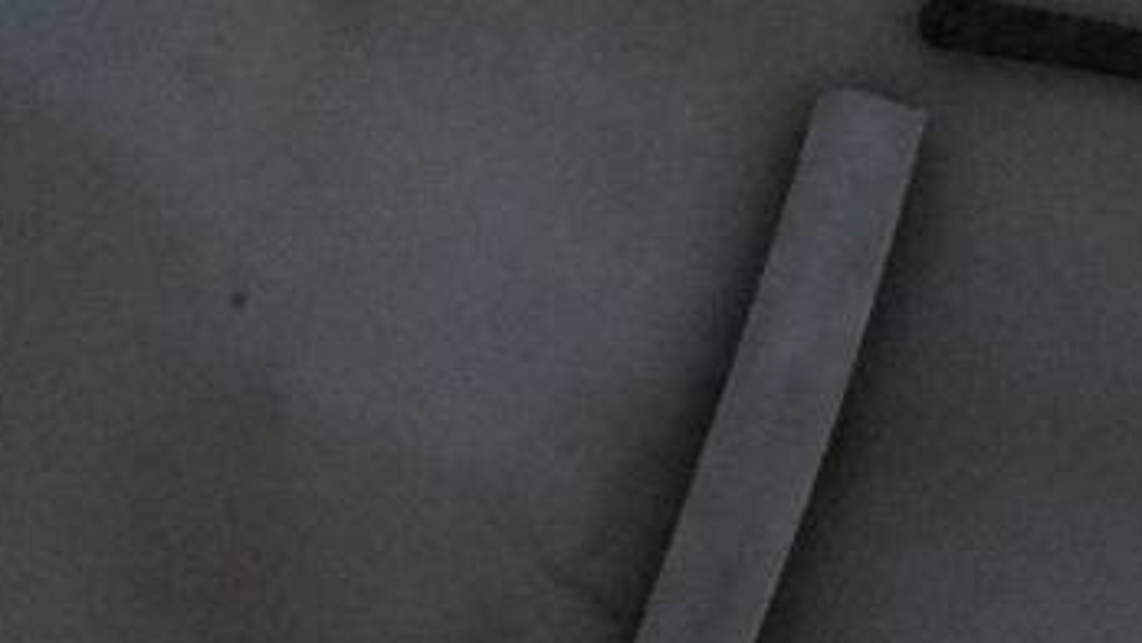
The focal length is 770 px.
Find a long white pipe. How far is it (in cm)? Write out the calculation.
Pixel: (864, 136)
Opposite edges: (725, 389), (833, 425)
Apparent size = √((833 − 725)² + (425 − 389)²) = 114 px
Actual size ≈ 1.8 cm
Depth = focal length × actual size ÷ apparent size = 770 × 1.8 ÷ 114 = 12.2 cm
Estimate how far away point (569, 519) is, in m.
0.14
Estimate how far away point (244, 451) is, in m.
0.14
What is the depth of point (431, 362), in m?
0.14
